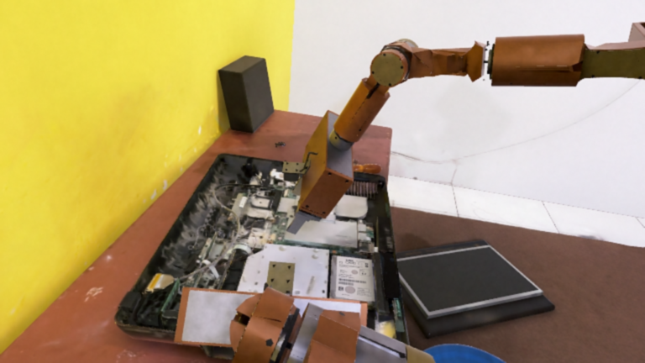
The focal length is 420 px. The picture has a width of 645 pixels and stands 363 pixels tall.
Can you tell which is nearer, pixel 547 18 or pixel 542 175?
pixel 547 18

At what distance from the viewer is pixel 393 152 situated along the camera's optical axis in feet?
6.473

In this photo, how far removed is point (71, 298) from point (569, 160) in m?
1.925

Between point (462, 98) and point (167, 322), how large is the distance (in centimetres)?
159.2

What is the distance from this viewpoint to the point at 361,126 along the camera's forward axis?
22.78 inches

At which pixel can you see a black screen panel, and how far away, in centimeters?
(489,291), 134.2 centimeters

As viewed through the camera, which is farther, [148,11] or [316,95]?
[316,95]

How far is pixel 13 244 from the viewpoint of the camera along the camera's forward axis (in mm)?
526

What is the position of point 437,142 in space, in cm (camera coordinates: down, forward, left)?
(-17.8, 191.1, -52.5)

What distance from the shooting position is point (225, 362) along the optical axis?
523 millimetres

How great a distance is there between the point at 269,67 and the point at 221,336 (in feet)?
4.281

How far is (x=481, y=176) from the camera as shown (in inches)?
76.81

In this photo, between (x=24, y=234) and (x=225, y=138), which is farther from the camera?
(x=225, y=138)

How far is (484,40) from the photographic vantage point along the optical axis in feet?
5.496

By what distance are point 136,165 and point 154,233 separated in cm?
13.7

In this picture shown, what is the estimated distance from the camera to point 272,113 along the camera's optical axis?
1.265m

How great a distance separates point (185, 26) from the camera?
86.2 centimetres

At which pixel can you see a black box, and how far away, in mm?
(250,88), 1102 mm

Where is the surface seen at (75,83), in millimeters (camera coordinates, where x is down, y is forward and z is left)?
(-136, 583, 344)
